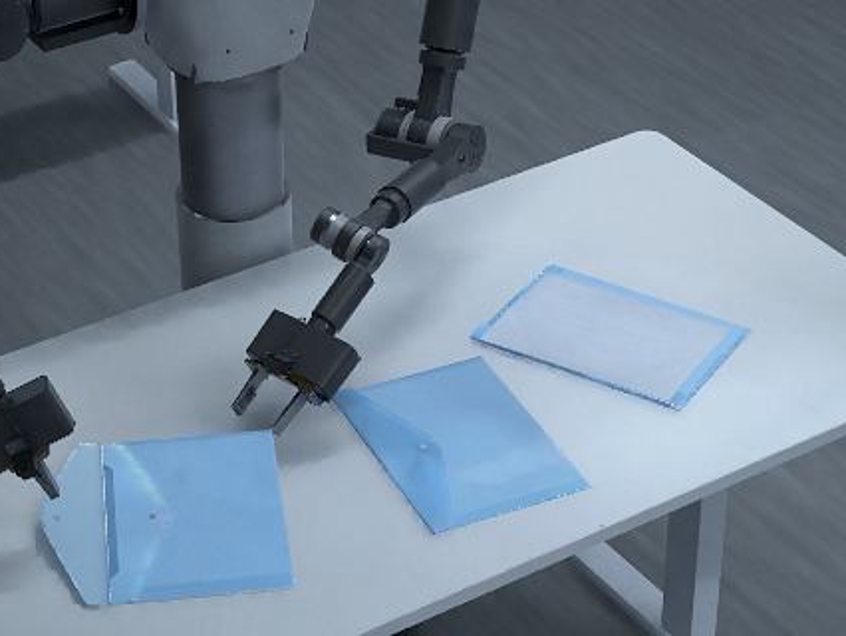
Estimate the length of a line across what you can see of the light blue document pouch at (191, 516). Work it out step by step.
True size ≈ 31.8 cm
Endpoints: (43, 529), (283, 508)
Size in pixels = sqrt((283 - 43)^2 + (529 - 508)^2) = 241 px
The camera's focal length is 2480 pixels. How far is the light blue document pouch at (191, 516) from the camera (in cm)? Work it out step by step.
Distance = focal length * true size / size in pixels = 2480 * 31.8 / 241 = 327.2 cm
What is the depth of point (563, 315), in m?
3.653
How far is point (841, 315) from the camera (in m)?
3.655
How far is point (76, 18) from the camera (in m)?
3.486
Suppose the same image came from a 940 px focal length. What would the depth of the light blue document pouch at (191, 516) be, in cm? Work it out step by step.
Distance = focal length * true size / size in pixels = 940 * 31.8 / 241 = 124.0 cm
